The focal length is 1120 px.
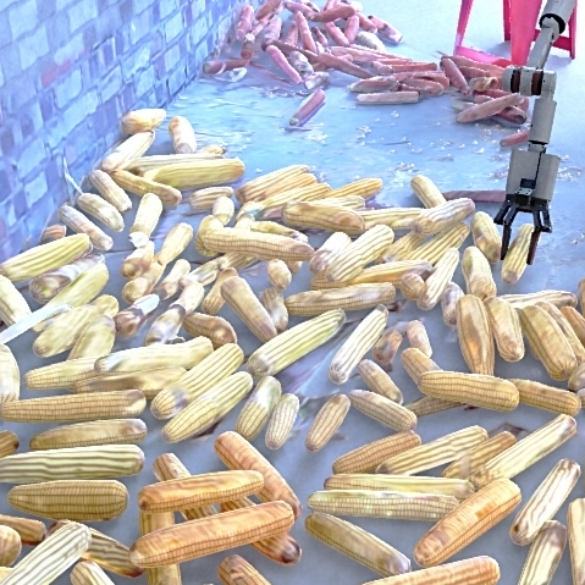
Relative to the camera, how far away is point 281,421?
5.436 feet

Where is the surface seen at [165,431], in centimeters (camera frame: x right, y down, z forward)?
(-18.5, 20.4, 165.3)

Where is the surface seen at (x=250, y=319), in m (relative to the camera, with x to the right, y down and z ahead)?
(-0.070, 0.046, 1.917)

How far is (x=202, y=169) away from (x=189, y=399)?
0.815 m

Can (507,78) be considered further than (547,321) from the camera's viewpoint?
Yes

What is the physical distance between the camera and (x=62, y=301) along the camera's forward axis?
6.462 feet

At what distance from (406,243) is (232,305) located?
14.78 inches

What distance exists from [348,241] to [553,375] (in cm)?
57.1

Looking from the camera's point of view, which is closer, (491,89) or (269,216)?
(269,216)

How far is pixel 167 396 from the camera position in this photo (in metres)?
1.716

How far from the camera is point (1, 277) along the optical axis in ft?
6.583

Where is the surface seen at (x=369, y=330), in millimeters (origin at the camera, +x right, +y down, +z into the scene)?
(129, 64, 1880)

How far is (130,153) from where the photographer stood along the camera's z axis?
8.224 ft

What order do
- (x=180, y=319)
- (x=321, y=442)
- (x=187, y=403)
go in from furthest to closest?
(x=180, y=319) → (x=187, y=403) → (x=321, y=442)

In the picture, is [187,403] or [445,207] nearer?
[187,403]

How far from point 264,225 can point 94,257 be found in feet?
1.083

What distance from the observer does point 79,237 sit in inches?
83.45

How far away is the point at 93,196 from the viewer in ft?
7.652

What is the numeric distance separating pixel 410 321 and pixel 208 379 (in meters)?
0.367

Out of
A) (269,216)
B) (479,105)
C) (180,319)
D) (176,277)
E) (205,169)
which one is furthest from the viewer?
(479,105)

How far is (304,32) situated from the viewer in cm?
312.3

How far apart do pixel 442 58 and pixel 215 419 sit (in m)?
1.620

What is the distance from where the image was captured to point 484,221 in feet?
7.153
